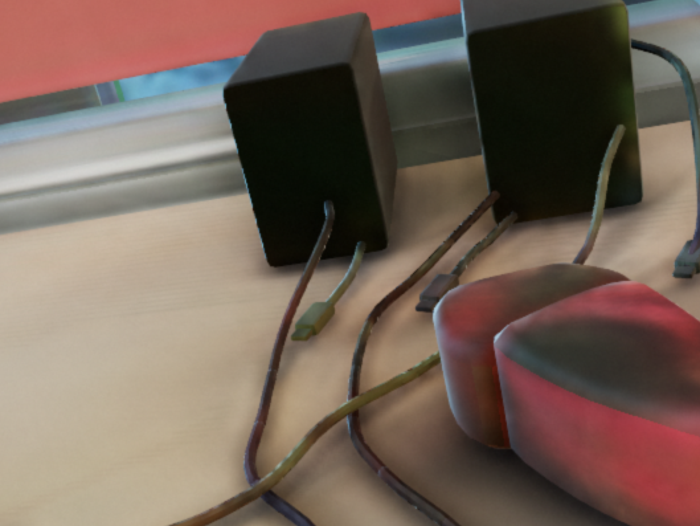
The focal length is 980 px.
Of the black power adapter at pixel [316, 121] and point [621, 501], the shallower in depth is point [621, 501].
The camera sees the dark cable connector at pixel [436, 290] at a depth of 43.3 centimetres.
The segment joining the dark reddish-brown cable at pixel [269, 383] and the black power adapter at pixel [316, 121] has a length of 14.0 centimetres.
